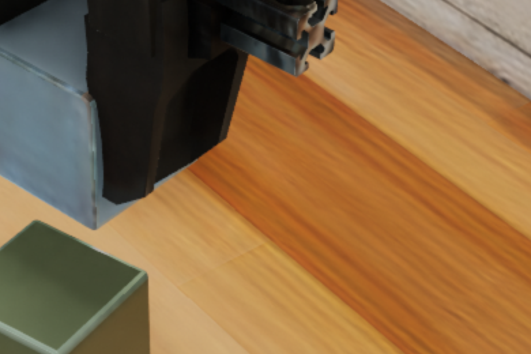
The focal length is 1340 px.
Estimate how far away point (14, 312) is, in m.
0.257
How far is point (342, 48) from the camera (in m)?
0.436
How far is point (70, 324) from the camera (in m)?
0.256
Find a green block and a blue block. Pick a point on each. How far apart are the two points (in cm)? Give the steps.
Green block: pixel (78, 319), depth ≈ 25.7 cm
Blue block: pixel (66, 147), depth ≈ 23.6 cm
Difference across the image ≈ 3.0 cm
Depth difference = 25.7 − 23.6 = 2.1 cm
Distance = √(difference across the image² + depth difference²) = √(3.0² + 2.1²) = 3.7 cm
